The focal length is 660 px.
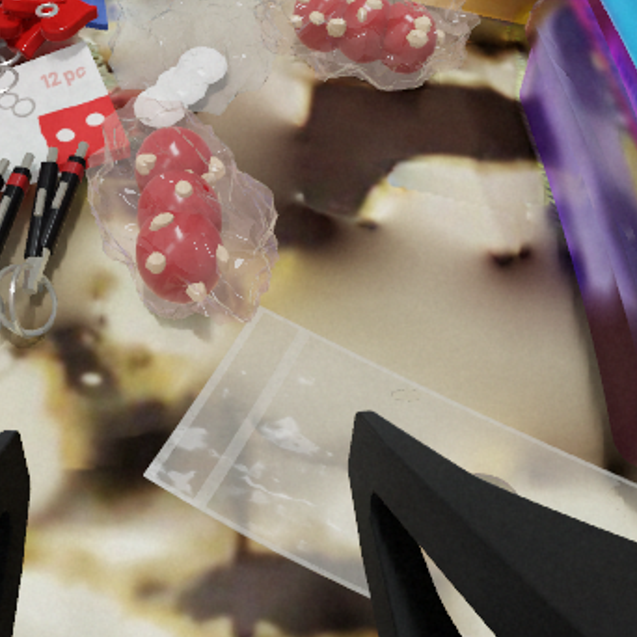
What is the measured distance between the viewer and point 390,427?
103 millimetres

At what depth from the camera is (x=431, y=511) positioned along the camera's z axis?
0.081 meters

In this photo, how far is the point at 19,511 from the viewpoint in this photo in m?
0.102

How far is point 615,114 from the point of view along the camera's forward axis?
21.6cm

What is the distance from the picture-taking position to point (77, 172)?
21.5 centimetres

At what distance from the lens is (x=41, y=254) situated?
20.2 cm

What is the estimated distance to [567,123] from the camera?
0.223 m

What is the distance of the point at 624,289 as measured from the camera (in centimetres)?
19.2

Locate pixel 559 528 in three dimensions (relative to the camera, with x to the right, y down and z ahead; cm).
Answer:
(2.7, 2.4, 6.8)

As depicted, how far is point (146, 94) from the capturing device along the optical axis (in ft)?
0.799
